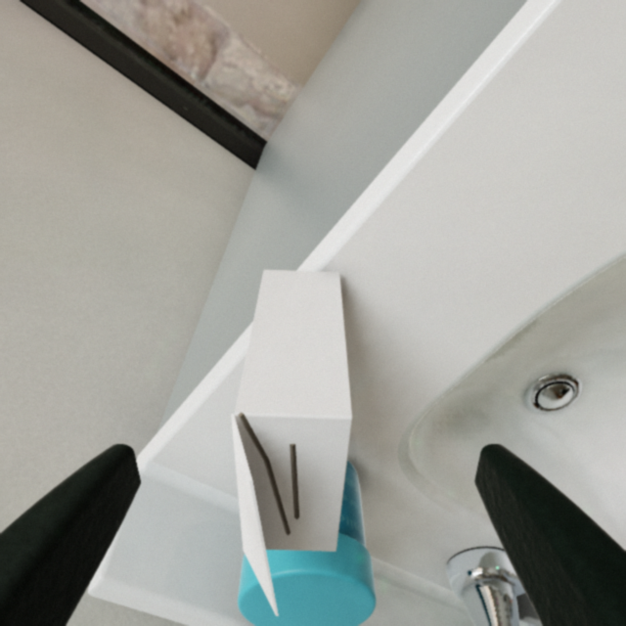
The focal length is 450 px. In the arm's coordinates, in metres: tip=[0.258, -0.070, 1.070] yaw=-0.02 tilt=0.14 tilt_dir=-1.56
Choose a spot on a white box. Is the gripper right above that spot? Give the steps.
White box: at (289, 332)
Going straight down, the gripper lands at: (309, 59)
Gap right in the image ≈ -0.005 m
Gap up in the image ≈ -0.010 m
Image right, in the arm's axes = (cos(yaw), sin(yaw)) = (cos(-0.02), sin(-0.02)) = (1.000, -0.020)
Image up, in the arm's axes = (-sin(yaw), cos(yaw)) = (0.020, 1.000)
Move = gap right × image right + gap up × image up = -0.005 × (1.000, -0.020) + (-0.010) × (0.020, 1.000) = (-0.005, -0.010) m
Goal = tip + move = (0.258, -0.070) + (-0.005, -0.010) = (0.253, -0.080) m
Length of the move = √((-0.005)² + (-0.010)²) = 0.011 m
Lined up (within 0.02 m)? 0.011 < 0.02, so yes
